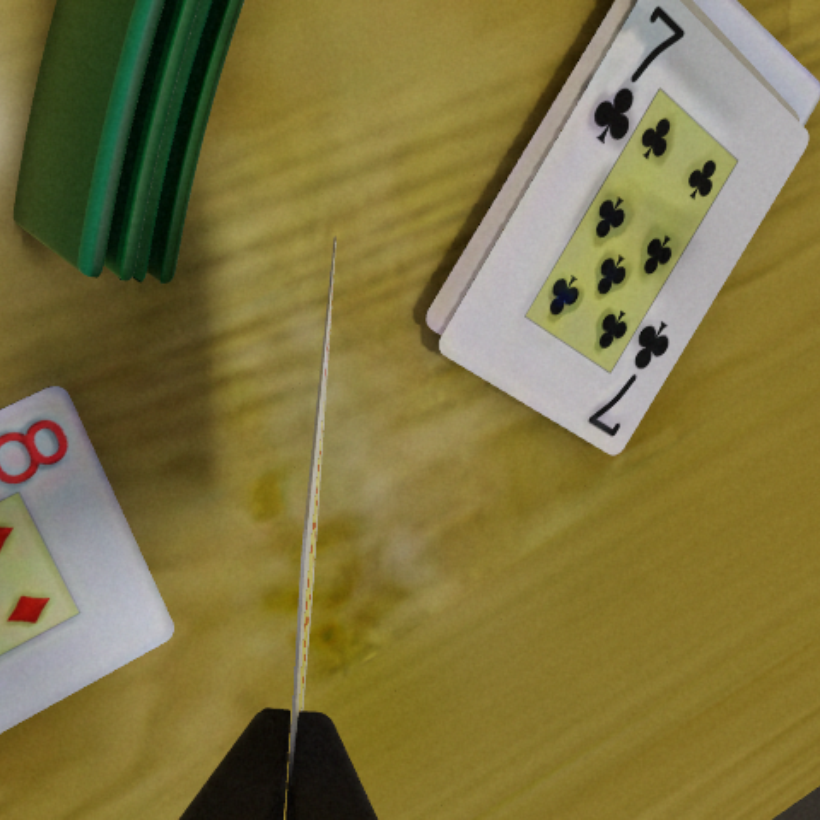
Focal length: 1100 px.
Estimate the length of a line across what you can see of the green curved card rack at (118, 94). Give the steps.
Physical span ≈ 2.9 cm
Opposite edges: (32, 104), (201, 147)
Span in pixels = √((201 − 32)² + (147 − 104)²) = 174 px
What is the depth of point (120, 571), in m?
0.221
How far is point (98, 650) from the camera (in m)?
0.225
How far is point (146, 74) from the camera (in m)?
0.159
